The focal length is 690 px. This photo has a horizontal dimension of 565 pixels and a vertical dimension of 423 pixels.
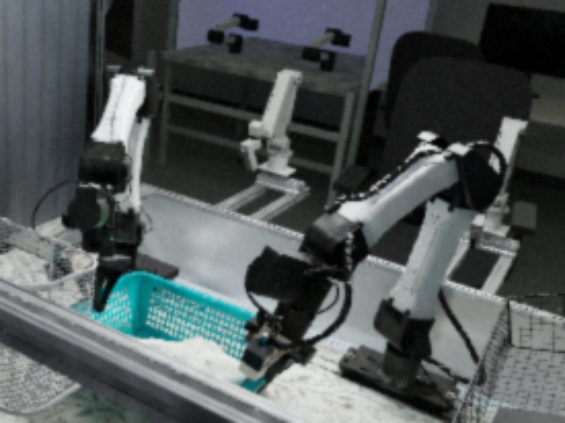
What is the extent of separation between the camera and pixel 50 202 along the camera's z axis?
65.35 inches

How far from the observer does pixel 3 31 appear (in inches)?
53.32

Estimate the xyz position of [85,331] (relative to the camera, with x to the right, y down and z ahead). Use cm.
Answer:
(-13.1, 8.0, 43.7)

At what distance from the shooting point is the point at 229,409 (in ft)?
1.245

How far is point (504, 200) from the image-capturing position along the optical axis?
184.3 centimetres

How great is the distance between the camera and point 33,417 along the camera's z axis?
1006 mm

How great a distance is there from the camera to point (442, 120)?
2.648 metres

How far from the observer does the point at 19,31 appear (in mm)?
1396

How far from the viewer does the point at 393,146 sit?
2.714m

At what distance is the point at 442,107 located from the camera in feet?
8.666
